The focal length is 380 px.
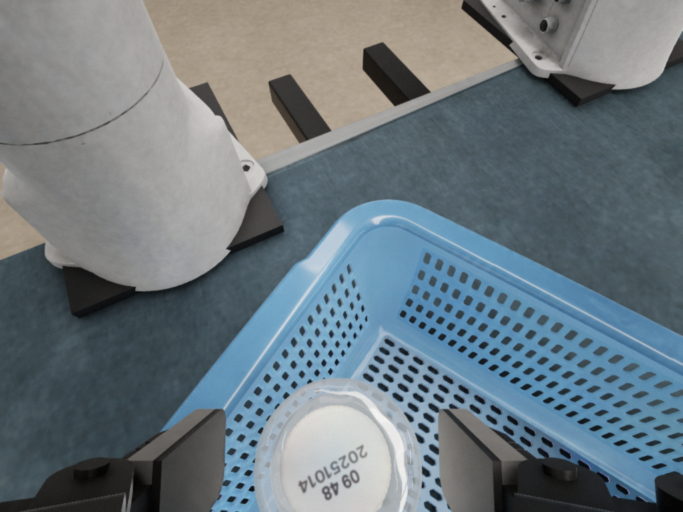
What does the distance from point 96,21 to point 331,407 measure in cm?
18.3

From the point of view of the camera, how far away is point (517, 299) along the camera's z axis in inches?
8.03

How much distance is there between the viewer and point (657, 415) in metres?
0.204

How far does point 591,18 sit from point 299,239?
34.7 centimetres

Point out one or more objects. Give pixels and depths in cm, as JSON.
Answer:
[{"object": "blue basket", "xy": [371, 241], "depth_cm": 22.3}]

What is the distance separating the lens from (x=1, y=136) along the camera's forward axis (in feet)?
0.589

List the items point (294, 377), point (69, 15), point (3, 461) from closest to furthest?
point (69, 15) < point (294, 377) < point (3, 461)

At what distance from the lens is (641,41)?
370mm

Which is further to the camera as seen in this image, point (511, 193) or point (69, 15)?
point (511, 193)

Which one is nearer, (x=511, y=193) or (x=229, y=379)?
(x=229, y=379)

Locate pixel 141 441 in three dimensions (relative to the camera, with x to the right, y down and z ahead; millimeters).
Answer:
(-133, 123, 256)

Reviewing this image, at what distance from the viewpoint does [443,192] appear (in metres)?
0.352

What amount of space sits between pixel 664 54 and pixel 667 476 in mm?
491

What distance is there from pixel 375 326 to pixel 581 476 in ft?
0.739

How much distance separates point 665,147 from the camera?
14.79 inches

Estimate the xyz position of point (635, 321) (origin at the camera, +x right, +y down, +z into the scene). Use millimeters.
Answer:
(144, 32, 187)

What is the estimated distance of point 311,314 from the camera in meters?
0.202

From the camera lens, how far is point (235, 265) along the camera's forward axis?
318 millimetres
